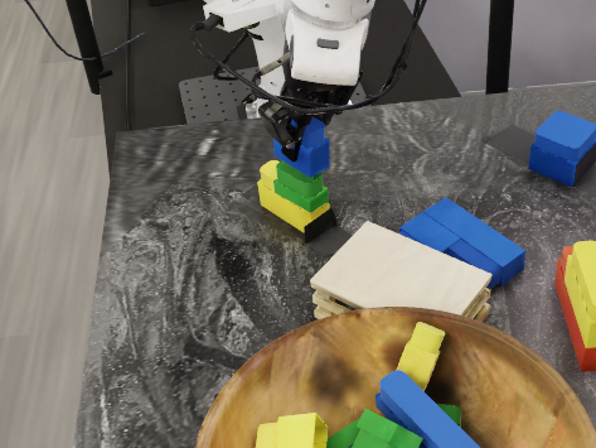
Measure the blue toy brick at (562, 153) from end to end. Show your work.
Real size ≈ 8.4 cm
Edges: (553, 179), (577, 116)
Apparent size = √((577 − 553)² + (179 − 116)²) = 67 px
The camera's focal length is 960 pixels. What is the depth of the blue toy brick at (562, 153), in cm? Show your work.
Depth = focal length × real size / apparent size = 960 × 8.4 / 67 = 120.4 cm
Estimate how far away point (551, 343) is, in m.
1.024
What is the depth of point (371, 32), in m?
1.811
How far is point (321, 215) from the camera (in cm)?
115.1
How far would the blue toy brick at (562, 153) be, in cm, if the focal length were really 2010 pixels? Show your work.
Depth = focal length × real size / apparent size = 2010 × 8.4 / 67 = 252.0 cm
